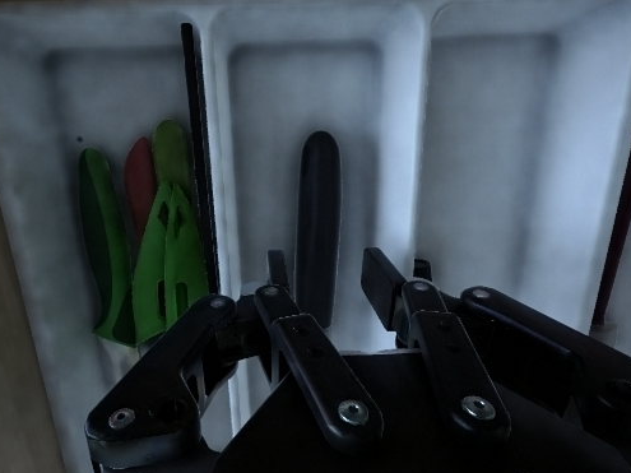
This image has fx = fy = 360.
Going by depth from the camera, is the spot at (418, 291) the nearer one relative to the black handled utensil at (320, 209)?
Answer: Yes.
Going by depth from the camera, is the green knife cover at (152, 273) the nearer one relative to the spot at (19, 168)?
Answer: No.
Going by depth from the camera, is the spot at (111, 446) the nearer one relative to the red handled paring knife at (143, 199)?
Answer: Yes.
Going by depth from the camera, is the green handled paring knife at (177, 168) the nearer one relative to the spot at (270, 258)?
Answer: No.
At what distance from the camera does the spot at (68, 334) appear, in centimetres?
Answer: Around 17.9 centimetres.
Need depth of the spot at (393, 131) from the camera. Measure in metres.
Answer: Around 0.187 metres.
